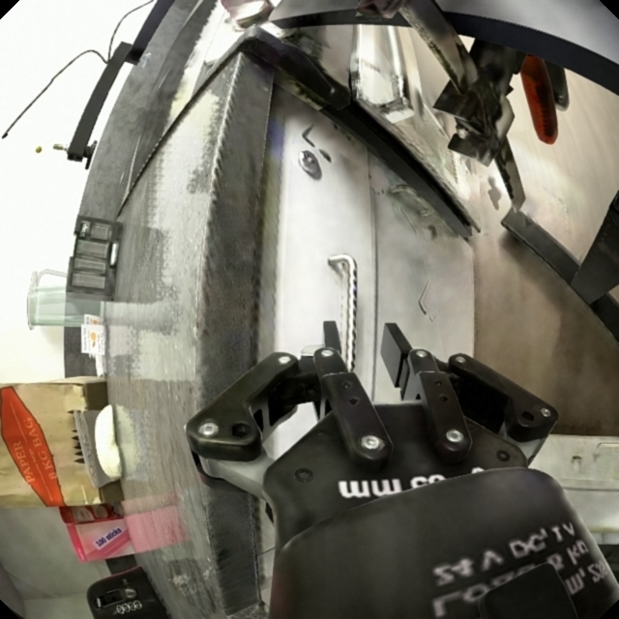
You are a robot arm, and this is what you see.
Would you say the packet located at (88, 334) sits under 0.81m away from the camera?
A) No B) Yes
B) Yes
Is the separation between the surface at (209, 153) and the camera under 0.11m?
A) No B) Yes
A) No
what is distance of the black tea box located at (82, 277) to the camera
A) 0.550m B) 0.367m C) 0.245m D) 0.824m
B) 0.367m
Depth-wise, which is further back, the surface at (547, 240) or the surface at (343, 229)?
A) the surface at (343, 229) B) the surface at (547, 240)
B) the surface at (547, 240)
